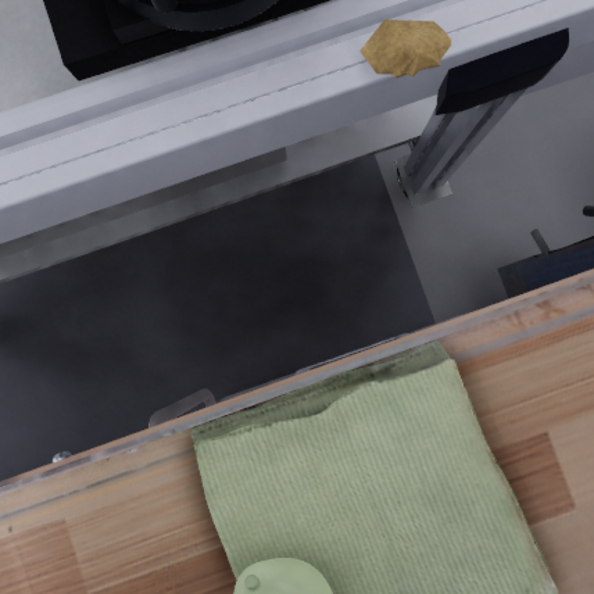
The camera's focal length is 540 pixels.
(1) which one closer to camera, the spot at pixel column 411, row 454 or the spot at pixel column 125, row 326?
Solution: The spot at pixel column 411, row 454
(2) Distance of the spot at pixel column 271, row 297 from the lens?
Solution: Approximately 75.0 cm
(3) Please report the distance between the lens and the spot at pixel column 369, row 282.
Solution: Approximately 74.7 cm
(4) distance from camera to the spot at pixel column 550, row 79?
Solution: Approximately 75.8 cm
